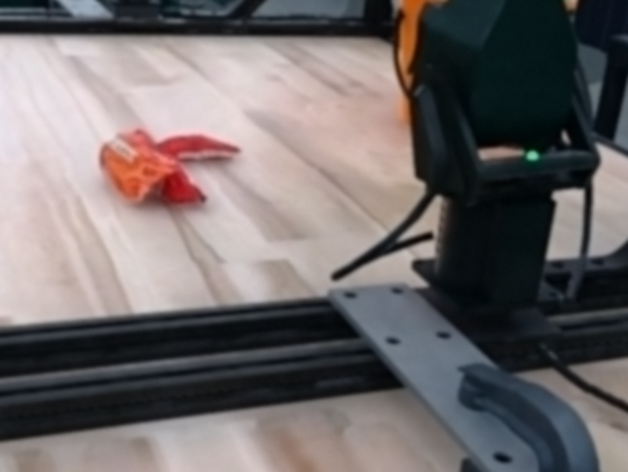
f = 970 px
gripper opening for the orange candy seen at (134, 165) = 2 inches
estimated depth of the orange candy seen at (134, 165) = 28 inches
